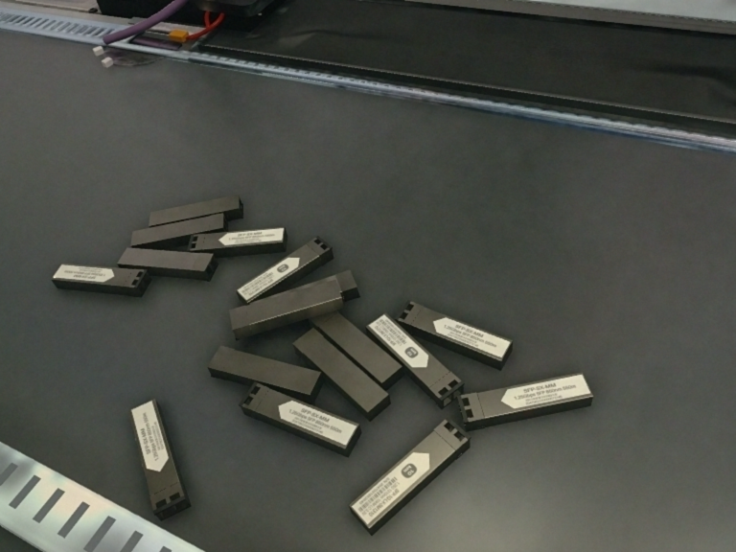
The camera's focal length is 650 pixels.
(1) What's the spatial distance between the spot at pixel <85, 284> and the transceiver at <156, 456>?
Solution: They're about 13.2 cm apart.
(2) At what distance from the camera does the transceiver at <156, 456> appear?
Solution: 29.1 cm or so.
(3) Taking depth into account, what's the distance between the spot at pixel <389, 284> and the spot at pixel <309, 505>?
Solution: Around 12.7 cm, point to point.
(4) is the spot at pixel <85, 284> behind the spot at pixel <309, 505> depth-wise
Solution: yes
